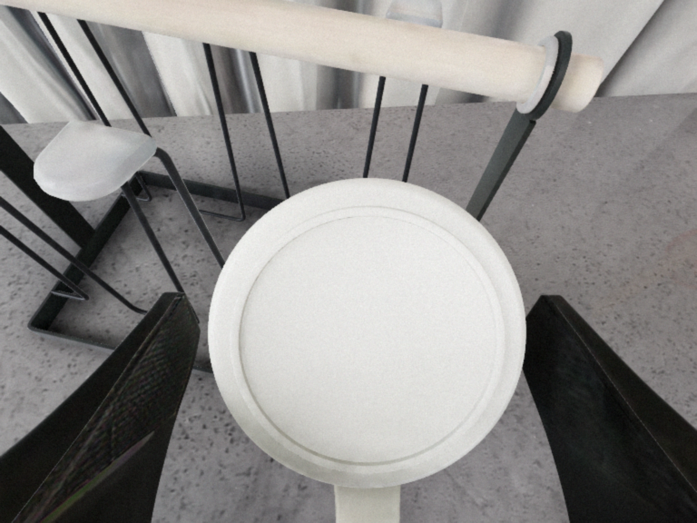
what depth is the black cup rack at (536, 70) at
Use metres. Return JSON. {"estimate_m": 0.092}
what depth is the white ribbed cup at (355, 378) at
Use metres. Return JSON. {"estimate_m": 0.085}
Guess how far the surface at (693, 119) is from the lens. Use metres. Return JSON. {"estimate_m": 0.379}
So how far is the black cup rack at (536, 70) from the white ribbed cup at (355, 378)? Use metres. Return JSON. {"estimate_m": 0.087}
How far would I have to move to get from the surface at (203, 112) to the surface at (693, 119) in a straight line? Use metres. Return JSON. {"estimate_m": 0.489}
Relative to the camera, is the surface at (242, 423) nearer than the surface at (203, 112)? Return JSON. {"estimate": true}
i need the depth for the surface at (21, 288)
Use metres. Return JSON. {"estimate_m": 0.237}
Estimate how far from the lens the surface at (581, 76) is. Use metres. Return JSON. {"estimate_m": 0.091}
